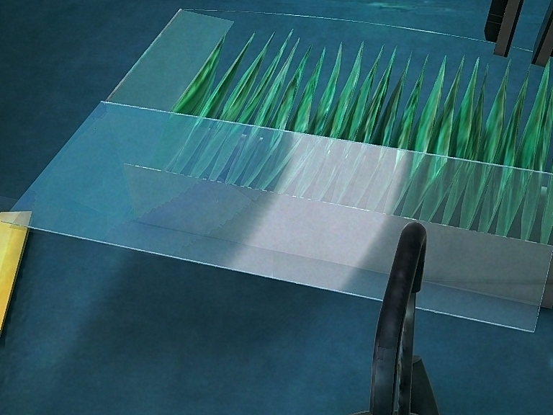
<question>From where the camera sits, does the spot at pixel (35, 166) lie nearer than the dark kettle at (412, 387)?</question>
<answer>no</answer>
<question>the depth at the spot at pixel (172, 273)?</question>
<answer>about 563 millimetres</answer>
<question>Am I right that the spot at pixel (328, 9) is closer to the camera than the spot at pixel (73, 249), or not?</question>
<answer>no</answer>
